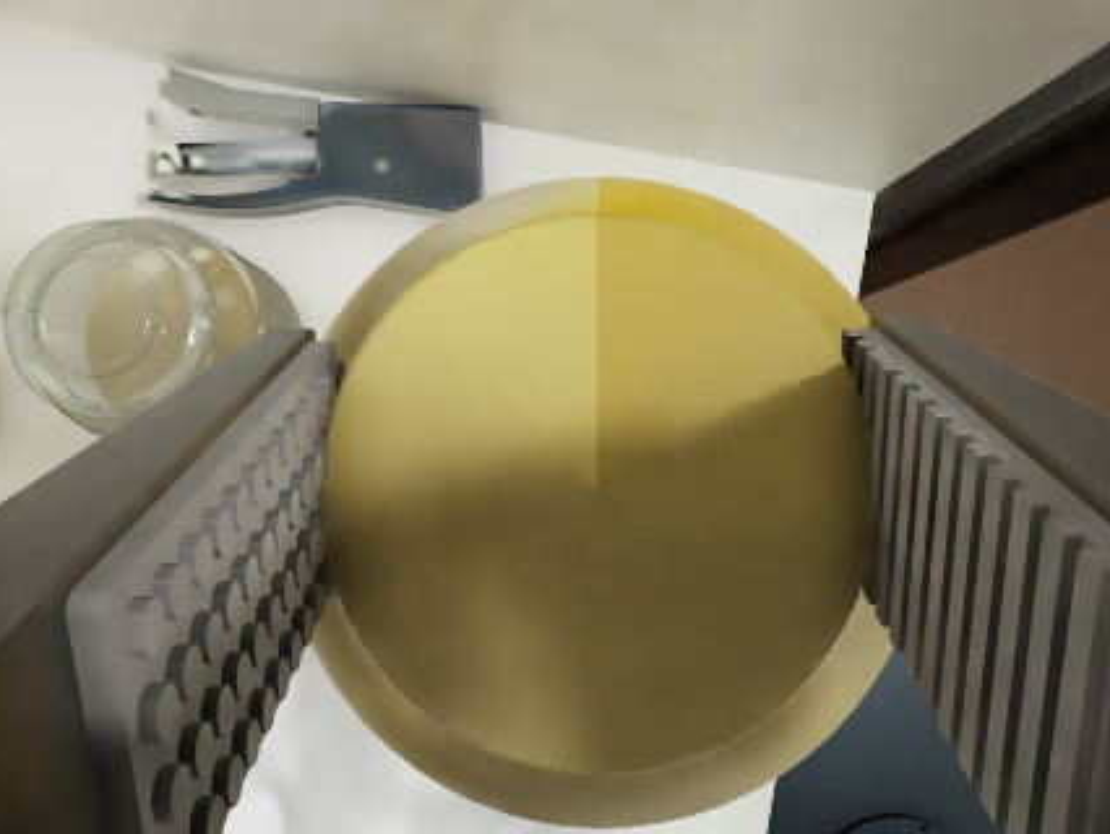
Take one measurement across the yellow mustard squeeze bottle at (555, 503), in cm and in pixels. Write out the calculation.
Physical span ≈ 4.9 cm
Edges: (318, 503), (872, 503)
Span in the image = 872 - 318 = 554 px
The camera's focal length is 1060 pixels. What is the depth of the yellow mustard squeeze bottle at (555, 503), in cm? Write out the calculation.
Distance from the camera = focal length * physical span / span in the image = 1060 * 4.9 / 554 = 9.4 cm
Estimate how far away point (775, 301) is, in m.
0.095
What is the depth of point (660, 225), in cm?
9.6
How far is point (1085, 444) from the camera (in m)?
0.067
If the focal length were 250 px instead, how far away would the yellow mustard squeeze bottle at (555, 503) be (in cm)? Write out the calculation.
Distance from the camera = focal length * physical span / span in the image = 250 * 4.9 / 554 = 2.2 cm
